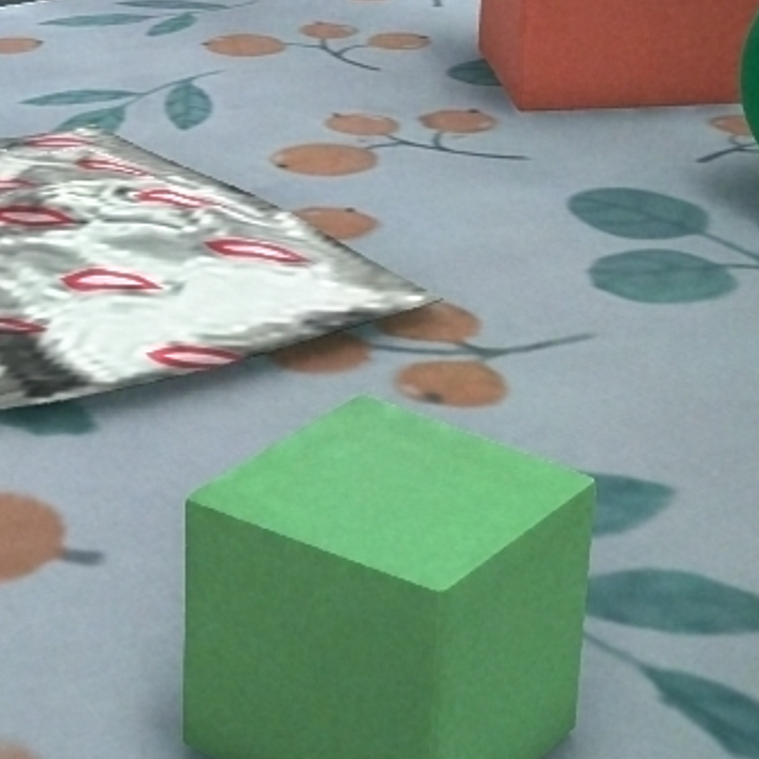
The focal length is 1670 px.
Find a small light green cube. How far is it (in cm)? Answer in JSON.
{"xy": [380, 656], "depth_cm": 19.3}
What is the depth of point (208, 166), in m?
0.44
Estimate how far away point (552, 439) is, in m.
0.30
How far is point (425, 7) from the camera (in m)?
0.59
